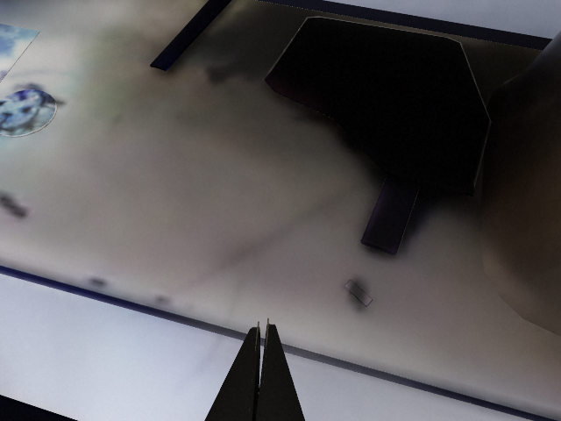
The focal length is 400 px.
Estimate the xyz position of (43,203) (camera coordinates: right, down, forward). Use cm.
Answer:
(-9.8, -0.3, 16.8)

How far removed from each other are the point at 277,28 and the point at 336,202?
0.109 metres

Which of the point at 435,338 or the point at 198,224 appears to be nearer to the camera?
the point at 435,338

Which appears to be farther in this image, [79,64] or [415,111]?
[79,64]

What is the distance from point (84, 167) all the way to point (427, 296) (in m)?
0.151

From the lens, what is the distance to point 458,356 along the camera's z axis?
140 mm

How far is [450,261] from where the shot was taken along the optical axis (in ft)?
0.512

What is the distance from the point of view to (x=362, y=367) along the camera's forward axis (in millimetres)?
139

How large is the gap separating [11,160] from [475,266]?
0.652 ft

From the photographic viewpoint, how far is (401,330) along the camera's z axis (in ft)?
0.473

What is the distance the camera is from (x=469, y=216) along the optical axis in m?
0.165

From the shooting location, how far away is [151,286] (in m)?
0.152

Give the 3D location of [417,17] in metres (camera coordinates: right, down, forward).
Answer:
(0.075, -0.105, 0.221)

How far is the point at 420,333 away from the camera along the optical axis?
0.144 metres

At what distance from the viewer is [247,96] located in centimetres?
19.5

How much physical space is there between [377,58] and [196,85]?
0.089 m

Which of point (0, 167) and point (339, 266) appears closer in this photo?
point (339, 266)
